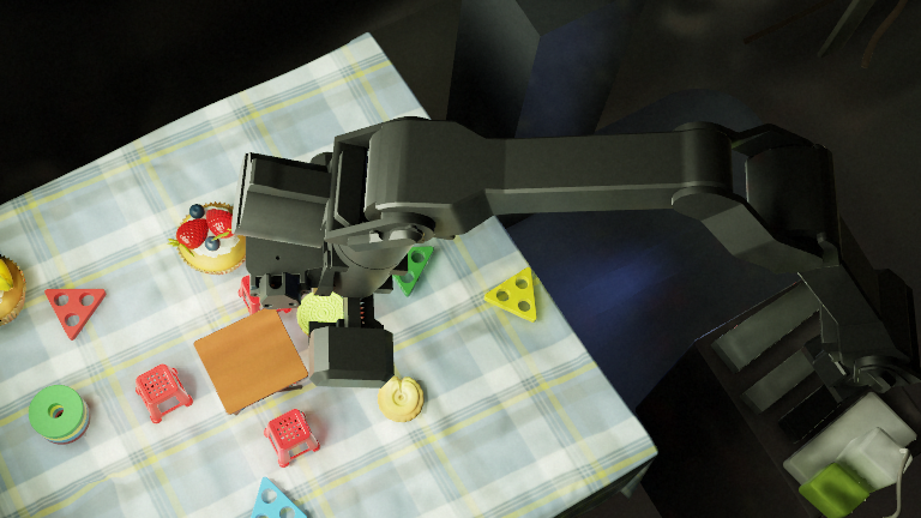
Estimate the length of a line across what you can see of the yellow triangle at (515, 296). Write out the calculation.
True size ~ 4.5 cm
Edges: (484, 300), (533, 294)
Size in pixels = sqrt((533 - 484)**2 + (300 - 294)**2) = 49 px
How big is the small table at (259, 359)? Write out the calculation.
True size ~ 7.4 cm
Edges: (212, 382), (293, 343)
Size in pixels = sqrt((293 - 212)**2 + (382 - 343)**2) = 90 px
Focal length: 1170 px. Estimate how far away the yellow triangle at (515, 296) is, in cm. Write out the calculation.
Depth = focal length * true size / size in pixels = 1170 * 4.5 / 49 = 107.4 cm
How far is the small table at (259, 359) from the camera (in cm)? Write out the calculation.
Depth = focal length * true size / size in pixels = 1170 * 7.4 / 90 = 96.2 cm
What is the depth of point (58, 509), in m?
0.987
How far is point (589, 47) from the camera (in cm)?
128.4
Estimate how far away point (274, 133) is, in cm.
112.7
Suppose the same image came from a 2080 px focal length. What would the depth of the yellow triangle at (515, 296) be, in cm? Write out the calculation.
Depth = focal length * true size / size in pixels = 2080 * 4.5 / 49 = 191.0 cm
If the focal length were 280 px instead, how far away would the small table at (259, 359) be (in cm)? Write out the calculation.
Depth = focal length * true size / size in pixels = 280 * 7.4 / 90 = 23.0 cm
